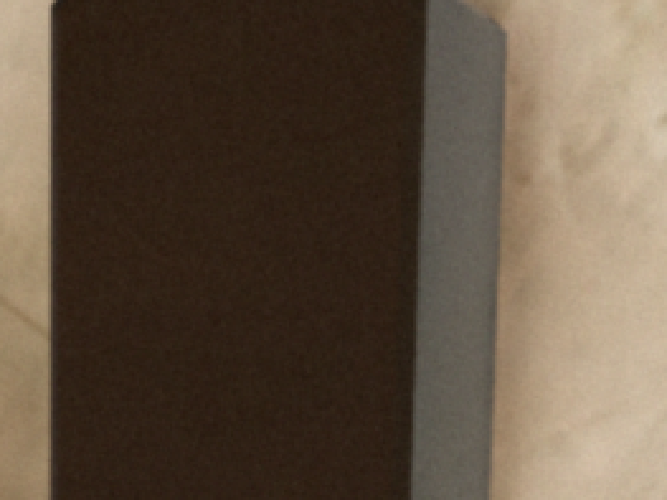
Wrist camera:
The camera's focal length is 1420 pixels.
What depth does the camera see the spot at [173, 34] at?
approximately 17.2 centimetres

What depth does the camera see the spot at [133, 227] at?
approximately 17.5 centimetres

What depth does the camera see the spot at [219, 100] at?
approximately 17.1 centimetres

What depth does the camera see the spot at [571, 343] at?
approximately 24.6 centimetres

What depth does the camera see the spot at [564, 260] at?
approximately 24.5 centimetres

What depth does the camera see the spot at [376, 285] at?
approximately 16.8 centimetres

